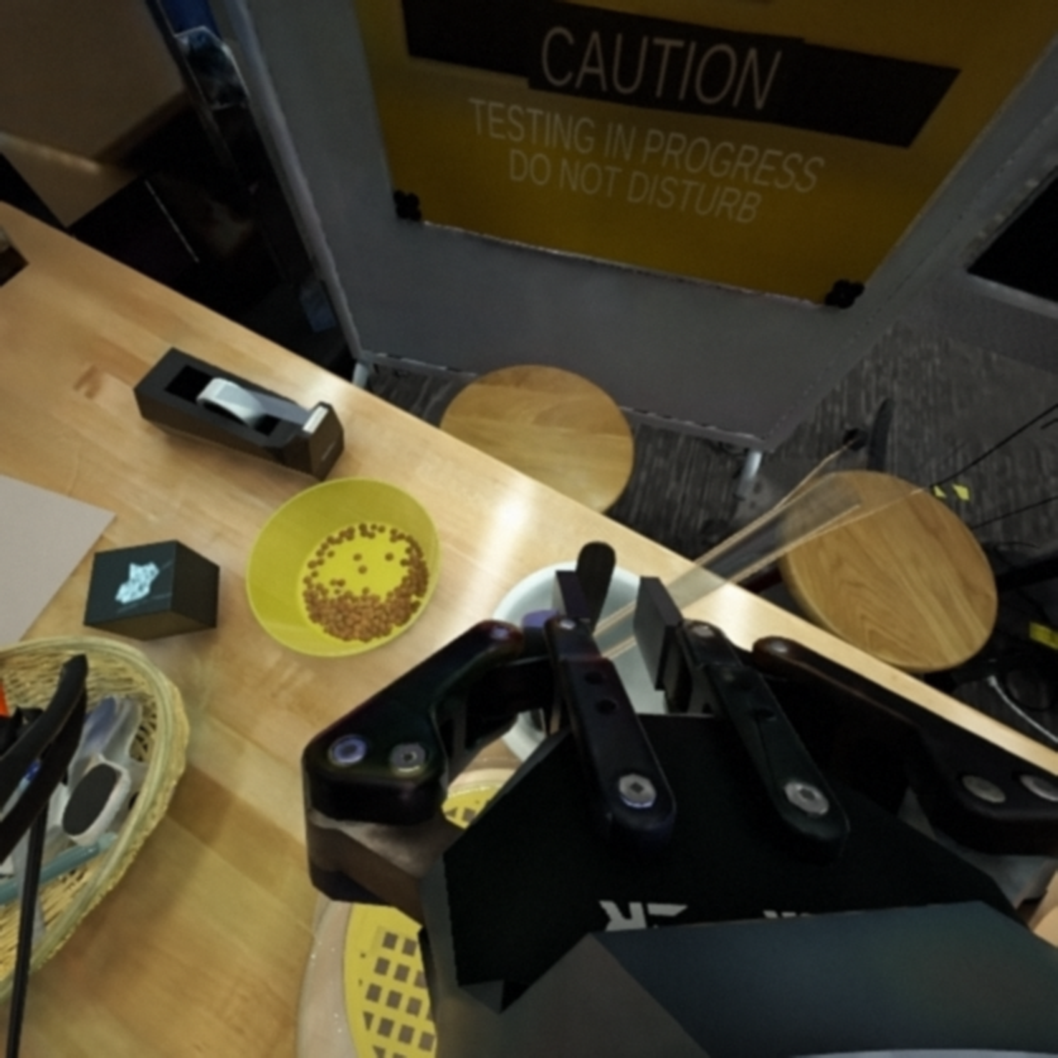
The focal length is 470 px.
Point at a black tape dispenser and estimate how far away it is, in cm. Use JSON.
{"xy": [219, 420], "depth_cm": 33.4}
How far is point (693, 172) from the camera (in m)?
0.754
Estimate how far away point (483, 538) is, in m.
0.361
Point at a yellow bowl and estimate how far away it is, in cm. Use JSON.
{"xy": [285, 620], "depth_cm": 30.4}
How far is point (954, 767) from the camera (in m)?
0.083
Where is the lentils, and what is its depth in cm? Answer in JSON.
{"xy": [384, 629], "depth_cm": 32.2}
